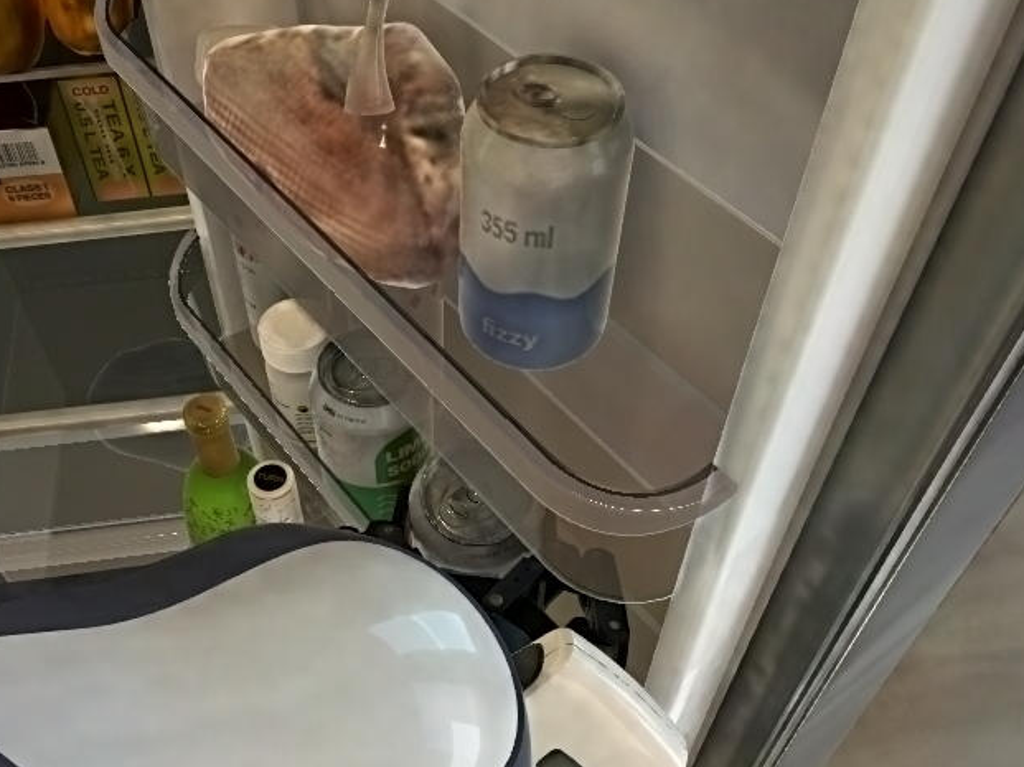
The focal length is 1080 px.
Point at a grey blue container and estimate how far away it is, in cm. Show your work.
Pixel: (548, 299)
Opposite edges: (544, 369), (548, 53)
Size in the image = √((548 - 544)² + (369 - 53)²) = 316 px
Physical size ≈ 12.7 cm
Distance = focal length × physical size / size in the image = 1080 × 12.7 / 316 = 43.4 cm
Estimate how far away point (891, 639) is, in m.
0.485
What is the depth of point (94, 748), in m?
0.187
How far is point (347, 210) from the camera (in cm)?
48.9
